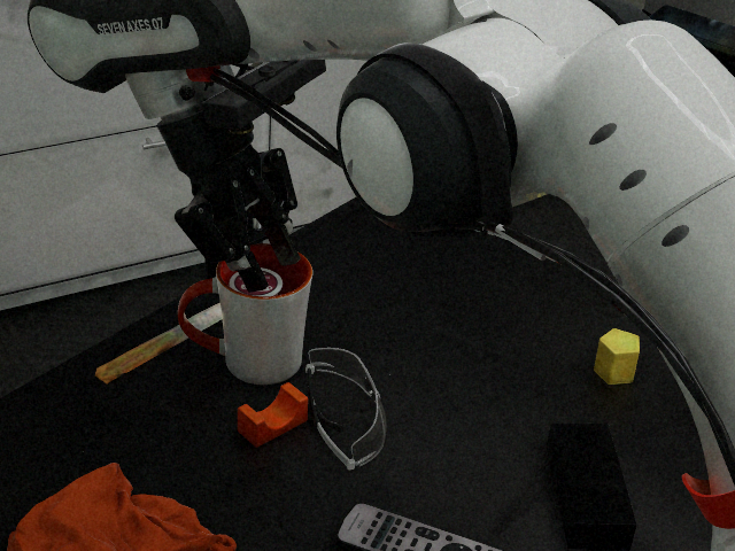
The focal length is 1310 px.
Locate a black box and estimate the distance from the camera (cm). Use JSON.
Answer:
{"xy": [585, 509], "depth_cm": 110.3}

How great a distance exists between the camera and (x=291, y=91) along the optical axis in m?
1.122

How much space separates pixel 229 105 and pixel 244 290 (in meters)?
0.222

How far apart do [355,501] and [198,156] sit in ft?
1.082

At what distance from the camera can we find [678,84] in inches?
25.44

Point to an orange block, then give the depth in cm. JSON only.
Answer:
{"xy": [295, 402], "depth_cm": 120.2}

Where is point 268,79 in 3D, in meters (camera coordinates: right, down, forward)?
(-0.084, -0.165, 1.107)

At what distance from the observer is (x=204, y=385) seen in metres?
1.255

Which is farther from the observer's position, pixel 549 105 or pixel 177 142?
pixel 177 142

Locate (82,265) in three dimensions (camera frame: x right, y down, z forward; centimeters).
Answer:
(-59.0, -2.0, 270.9)

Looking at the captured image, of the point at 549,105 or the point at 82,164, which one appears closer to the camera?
the point at 549,105

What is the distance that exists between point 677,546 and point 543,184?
52.3 centimetres

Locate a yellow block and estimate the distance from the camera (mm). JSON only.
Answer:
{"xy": [618, 348], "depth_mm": 1270}

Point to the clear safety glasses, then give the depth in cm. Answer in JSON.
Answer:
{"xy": [365, 447], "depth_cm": 116.6}

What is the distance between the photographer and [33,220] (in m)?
2.596

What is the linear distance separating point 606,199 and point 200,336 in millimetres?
674

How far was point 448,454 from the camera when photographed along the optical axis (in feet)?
3.918

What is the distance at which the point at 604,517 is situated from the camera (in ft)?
3.599

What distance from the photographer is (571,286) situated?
1420mm

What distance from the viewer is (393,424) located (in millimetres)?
1224

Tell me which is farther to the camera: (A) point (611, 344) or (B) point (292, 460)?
(A) point (611, 344)
